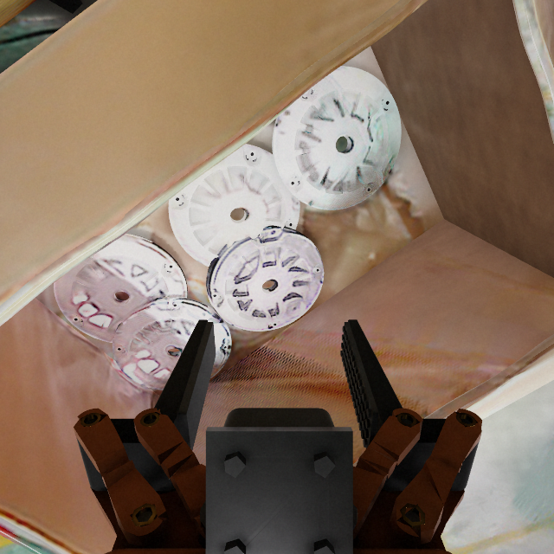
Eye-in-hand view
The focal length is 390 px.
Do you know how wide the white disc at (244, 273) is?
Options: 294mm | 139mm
139mm
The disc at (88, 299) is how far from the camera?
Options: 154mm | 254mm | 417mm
417mm
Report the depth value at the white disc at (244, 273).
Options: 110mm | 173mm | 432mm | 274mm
432mm
